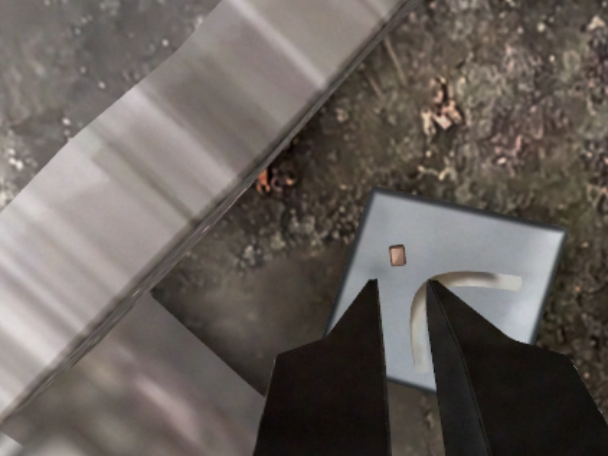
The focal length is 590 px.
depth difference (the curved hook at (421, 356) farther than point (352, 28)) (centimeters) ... 5
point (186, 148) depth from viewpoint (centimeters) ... 6
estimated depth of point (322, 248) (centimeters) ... 12
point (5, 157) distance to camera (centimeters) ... 12
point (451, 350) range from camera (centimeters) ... 7
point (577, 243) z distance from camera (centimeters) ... 11
